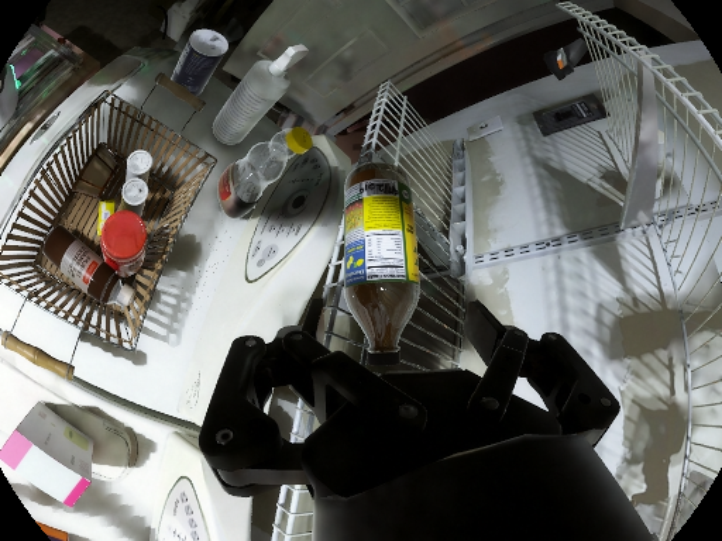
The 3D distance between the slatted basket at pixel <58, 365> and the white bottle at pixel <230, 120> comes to 49.3 centimetres.
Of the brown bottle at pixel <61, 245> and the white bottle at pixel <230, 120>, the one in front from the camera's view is the brown bottle.
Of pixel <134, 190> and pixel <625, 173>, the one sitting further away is pixel <625, 173>.
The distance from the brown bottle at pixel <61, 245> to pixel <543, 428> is 50.4 centimetres.
